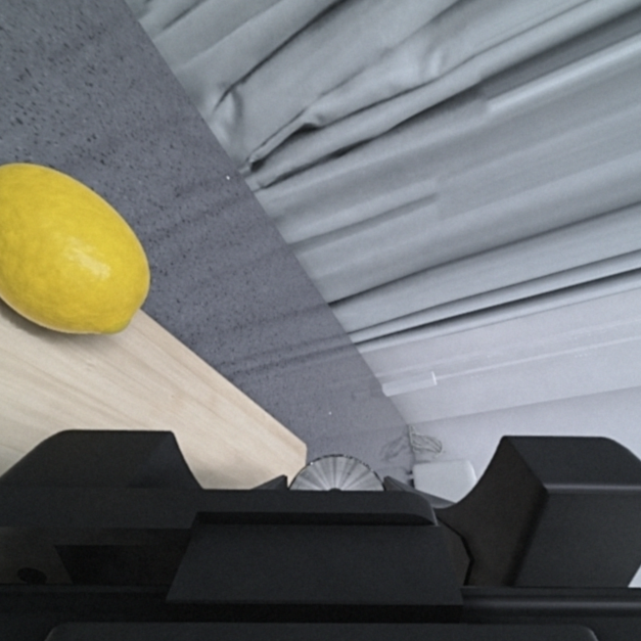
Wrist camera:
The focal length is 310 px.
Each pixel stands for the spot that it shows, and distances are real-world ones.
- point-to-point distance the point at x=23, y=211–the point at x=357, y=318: 63.0 cm
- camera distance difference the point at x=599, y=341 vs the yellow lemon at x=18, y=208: 65.7 cm
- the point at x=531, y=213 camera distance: 51.4 cm
